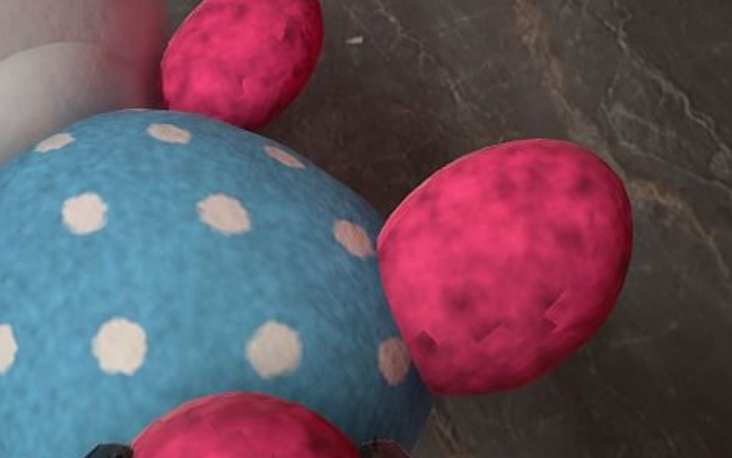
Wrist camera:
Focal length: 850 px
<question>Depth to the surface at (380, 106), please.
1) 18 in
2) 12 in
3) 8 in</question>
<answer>2)</answer>
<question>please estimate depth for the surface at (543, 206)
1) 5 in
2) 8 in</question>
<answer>1)</answer>
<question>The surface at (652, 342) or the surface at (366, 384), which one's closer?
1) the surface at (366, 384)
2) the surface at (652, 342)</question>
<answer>1)</answer>
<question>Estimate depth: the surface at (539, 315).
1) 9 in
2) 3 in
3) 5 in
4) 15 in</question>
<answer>3)</answer>
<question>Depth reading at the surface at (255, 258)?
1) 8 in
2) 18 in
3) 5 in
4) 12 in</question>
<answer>3)</answer>
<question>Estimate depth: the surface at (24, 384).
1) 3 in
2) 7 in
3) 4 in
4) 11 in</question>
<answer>3)</answer>
